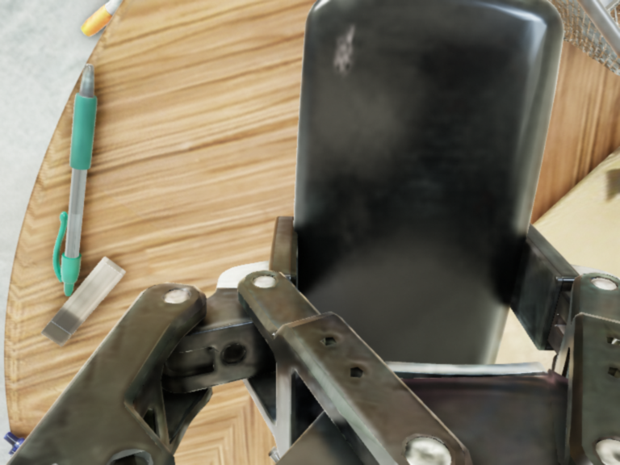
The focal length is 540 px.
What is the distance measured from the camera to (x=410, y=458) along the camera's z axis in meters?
0.070

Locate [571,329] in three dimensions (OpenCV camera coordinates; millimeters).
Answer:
(51, 19, 105)

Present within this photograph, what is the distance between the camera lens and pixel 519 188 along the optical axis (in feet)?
0.440

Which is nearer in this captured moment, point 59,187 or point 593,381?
point 593,381

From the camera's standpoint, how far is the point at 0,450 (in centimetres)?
108.2

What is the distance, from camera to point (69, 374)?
1.208ft

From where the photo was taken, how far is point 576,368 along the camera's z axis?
0.289 feet

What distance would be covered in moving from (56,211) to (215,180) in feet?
0.320

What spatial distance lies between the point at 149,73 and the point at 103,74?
0.025m

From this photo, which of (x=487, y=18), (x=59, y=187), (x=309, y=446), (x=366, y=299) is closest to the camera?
(x=309, y=446)

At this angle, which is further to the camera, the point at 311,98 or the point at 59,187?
the point at 59,187

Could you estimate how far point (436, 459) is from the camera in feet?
0.230

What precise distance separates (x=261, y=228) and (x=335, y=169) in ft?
0.613

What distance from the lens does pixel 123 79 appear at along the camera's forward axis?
28.7 cm

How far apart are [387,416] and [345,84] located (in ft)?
0.264

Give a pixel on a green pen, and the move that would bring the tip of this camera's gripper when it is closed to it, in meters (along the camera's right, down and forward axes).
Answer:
[69,278], offset (-0.172, 0.025, 0.155)

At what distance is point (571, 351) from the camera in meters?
0.096

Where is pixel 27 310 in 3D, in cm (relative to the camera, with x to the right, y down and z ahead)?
(-18.2, 5.0, 34.8)
